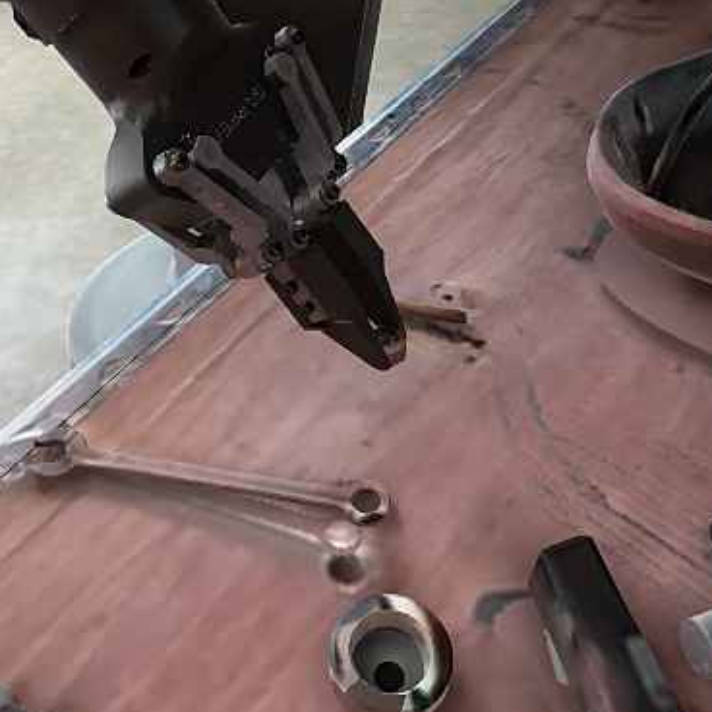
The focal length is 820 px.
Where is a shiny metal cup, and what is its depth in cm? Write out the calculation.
Position in the image: (343, 647)
Endpoints: (328, 659), (452, 659)
Size in pixels = 452 − 328 = 124 px
Real size ≈ 3.7 cm
Depth = focal length × real size / size in pixels = 820 × 3.7 / 124 = 24.5 cm
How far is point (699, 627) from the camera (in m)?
0.250
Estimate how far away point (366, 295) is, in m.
0.312
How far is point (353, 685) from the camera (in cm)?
24.4
